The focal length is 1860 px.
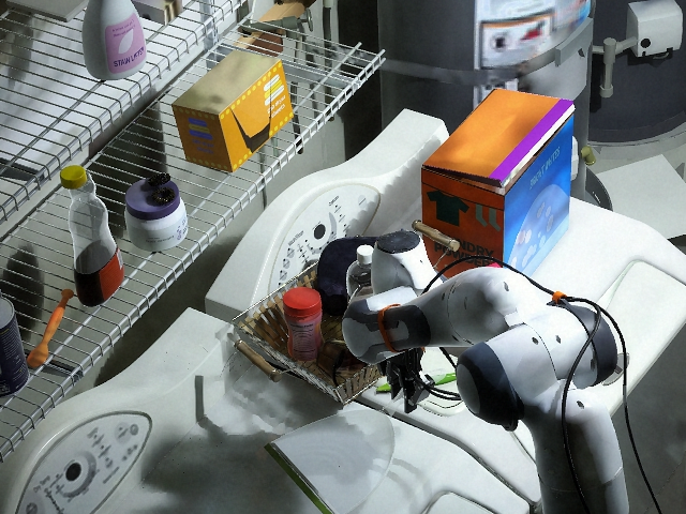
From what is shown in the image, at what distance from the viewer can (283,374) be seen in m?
3.276

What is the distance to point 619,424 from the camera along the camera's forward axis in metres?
3.349

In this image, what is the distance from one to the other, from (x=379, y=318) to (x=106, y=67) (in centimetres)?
55.5

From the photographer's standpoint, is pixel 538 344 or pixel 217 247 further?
pixel 217 247

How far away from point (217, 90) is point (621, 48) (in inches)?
54.13

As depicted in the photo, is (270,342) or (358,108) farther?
(358,108)

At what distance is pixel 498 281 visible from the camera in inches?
97.15

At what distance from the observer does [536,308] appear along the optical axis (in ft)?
8.098

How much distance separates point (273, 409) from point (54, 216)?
0.518m

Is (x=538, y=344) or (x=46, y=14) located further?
(x=46, y=14)

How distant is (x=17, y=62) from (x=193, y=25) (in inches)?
20.96

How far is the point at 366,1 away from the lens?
13.516ft

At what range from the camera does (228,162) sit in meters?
3.182

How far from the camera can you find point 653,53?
4292 mm

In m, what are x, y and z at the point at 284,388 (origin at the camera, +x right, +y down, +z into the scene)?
(-0.102, 0.230, 3.249)

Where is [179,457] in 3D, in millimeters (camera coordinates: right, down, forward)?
(-275, 339, 3132)

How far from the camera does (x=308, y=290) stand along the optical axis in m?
3.221

